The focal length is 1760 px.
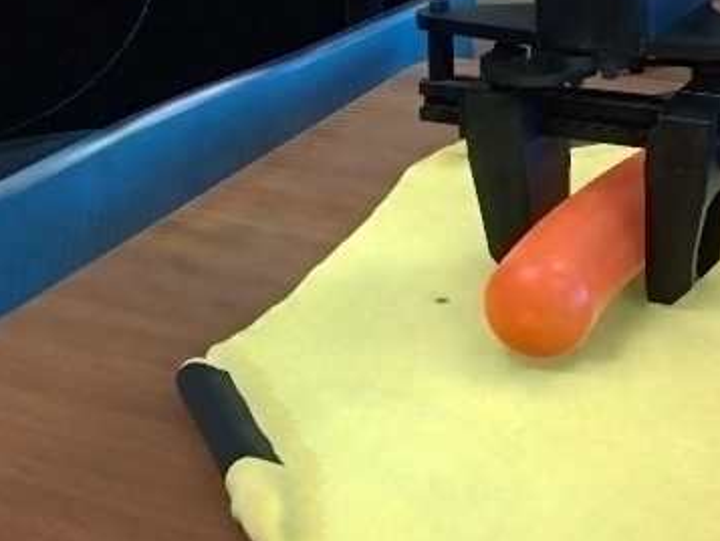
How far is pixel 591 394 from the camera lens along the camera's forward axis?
39.1cm

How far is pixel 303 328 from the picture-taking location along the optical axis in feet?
1.419

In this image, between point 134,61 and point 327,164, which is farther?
point 134,61

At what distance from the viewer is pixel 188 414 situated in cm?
39.9

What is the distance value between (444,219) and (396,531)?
162 mm

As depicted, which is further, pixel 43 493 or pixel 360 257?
pixel 360 257

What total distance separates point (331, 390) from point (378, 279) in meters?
0.061

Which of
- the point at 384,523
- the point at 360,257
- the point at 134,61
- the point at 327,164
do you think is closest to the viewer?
the point at 384,523

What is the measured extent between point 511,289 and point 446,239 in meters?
0.081

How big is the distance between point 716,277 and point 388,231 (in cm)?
9.0

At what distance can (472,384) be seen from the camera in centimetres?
39.8

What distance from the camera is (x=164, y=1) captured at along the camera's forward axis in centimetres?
157.3

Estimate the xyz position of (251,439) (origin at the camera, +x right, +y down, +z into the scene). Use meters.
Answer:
(-0.023, 0.035, 0.371)

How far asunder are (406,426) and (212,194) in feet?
0.535

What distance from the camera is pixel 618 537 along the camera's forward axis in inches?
13.42

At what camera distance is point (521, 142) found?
0.435 meters

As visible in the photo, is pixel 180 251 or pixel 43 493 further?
pixel 180 251

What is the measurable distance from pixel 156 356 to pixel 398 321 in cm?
6.0

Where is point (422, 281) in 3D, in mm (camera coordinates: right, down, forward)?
(16, 3, 454)

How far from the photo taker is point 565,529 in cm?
34.3

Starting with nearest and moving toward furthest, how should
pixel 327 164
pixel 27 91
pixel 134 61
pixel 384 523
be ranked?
pixel 384 523 < pixel 327 164 < pixel 27 91 < pixel 134 61

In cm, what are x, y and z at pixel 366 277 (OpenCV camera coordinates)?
(0.2, 0.2, 45.7)

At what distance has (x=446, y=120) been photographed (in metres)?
0.452
